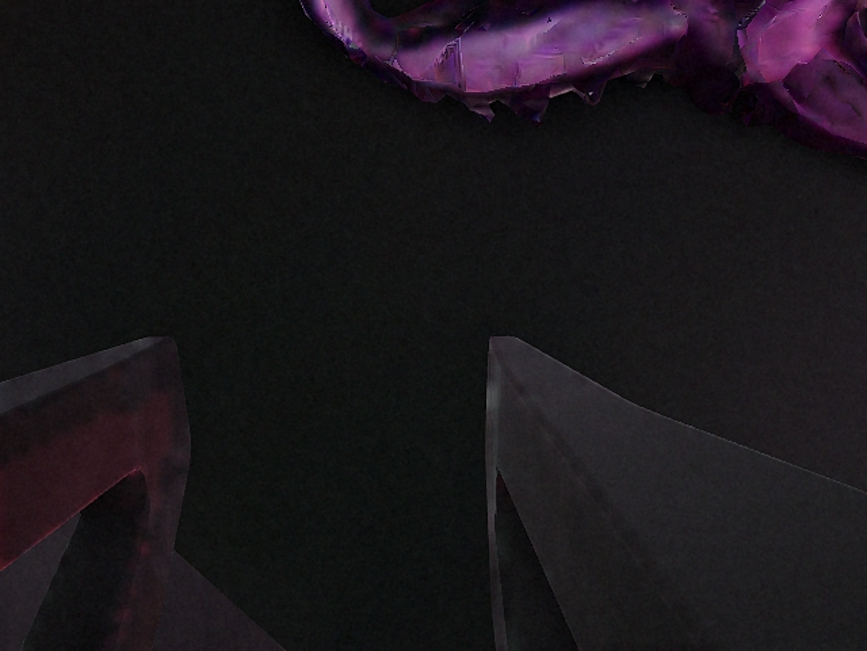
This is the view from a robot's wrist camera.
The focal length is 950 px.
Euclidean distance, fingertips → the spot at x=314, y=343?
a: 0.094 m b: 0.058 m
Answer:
b: 0.058 m
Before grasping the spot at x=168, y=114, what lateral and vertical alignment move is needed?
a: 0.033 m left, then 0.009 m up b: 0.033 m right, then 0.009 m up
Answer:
a: 0.033 m left, then 0.009 m up
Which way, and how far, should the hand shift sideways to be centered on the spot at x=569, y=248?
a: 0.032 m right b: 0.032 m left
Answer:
a: 0.032 m right
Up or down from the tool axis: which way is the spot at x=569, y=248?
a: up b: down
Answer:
b: down
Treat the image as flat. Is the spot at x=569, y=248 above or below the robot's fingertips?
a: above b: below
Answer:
a: above
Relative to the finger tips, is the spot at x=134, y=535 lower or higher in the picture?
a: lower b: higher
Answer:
a: lower
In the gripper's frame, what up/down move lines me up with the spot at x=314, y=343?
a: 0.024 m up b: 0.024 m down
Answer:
b: 0.024 m down
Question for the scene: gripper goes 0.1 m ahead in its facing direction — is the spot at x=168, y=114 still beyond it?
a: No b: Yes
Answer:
a: No
